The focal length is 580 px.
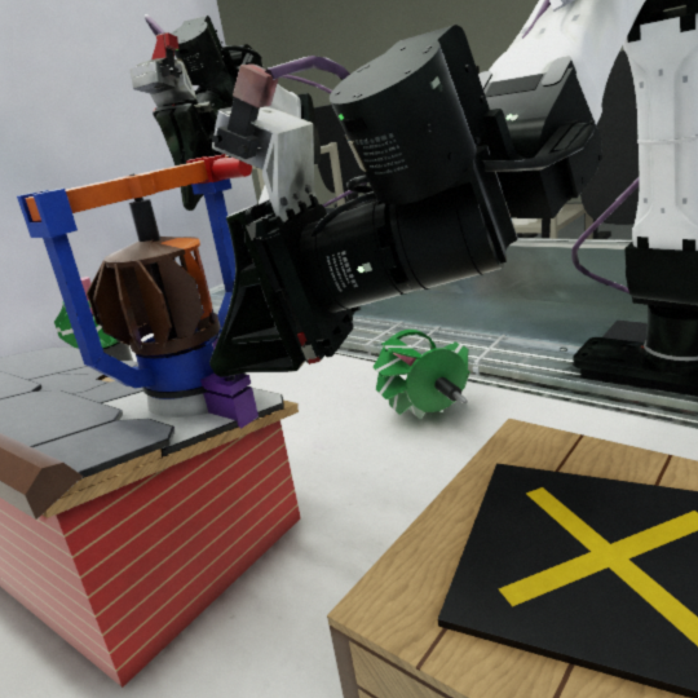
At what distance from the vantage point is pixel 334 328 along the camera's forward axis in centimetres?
35.7

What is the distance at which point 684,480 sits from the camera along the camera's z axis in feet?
1.088

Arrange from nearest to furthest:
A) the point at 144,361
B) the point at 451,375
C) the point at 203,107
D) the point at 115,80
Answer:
the point at 144,361
the point at 451,375
the point at 203,107
the point at 115,80

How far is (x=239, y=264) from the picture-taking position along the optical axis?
1.132 ft

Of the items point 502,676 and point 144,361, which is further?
point 144,361

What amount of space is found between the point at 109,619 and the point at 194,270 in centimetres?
22.9

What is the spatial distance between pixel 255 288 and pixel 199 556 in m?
0.195

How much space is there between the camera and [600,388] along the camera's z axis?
0.647 metres

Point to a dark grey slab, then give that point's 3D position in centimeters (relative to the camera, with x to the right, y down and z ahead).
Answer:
(584,596), at (10.3, 10.8, 26.3)

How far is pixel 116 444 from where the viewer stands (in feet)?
1.183

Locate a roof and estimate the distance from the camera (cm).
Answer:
(202, 480), 40.4 cm

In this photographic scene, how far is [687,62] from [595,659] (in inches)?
17.45

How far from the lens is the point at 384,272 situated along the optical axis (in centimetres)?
32.2

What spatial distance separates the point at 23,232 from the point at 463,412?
78.2cm

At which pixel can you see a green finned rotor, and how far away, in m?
(446,374), 0.585 m

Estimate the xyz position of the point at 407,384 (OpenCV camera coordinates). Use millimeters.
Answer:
(58, 35, 579)

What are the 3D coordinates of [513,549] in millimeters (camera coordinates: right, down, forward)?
(81, 99, 294)

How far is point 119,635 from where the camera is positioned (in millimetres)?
364

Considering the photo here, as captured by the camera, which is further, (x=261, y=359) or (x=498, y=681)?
(x=261, y=359)

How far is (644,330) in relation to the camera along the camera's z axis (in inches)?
28.32

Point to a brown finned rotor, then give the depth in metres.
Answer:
(151, 291), 0.379 metres
